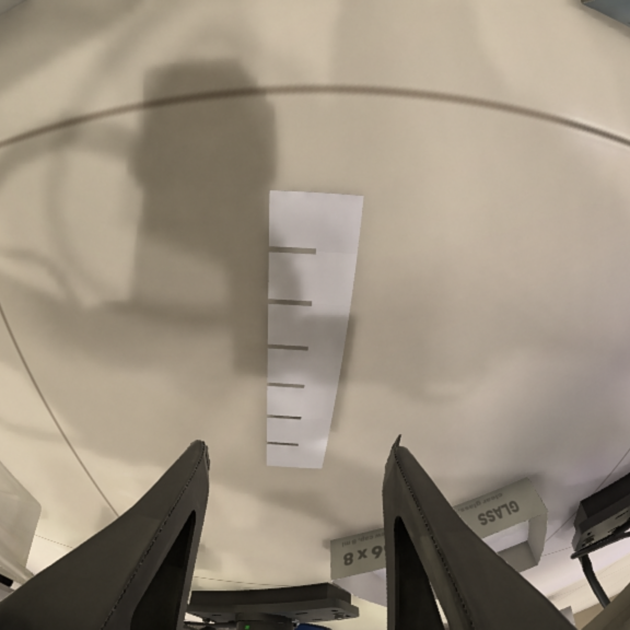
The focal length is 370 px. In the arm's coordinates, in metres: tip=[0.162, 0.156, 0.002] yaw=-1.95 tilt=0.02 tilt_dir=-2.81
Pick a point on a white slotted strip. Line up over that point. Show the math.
White slotted strip: at (291, 212)
Spot straight below the gripper: (302, 353)
Error right in the picture ~ -0.006 m
Error up in the picture ~ 0.055 m
Picture right, in the arm's axes = (cos(yaw), sin(yaw)) = (cos(-1.95), sin(-1.95)) = (-0.370, -0.929)
Picture up, in the arm's axes = (-sin(yaw), cos(yaw)) = (0.929, -0.370)
Move = error right * picture right + error up * picture up = -0.006 * (-0.370, -0.929) + 0.055 * (0.929, -0.370) = (0.053, -0.015) m
Target = tip + move = (0.162, 0.156) + (0.053, -0.015) = (0.215, 0.141) m
Length of the move = sqrt(0.053**2 + (-0.015)**2) = 0.055 m
Lined up to begin with (within 0.02 m)? 0.055 >= 0.02, so no
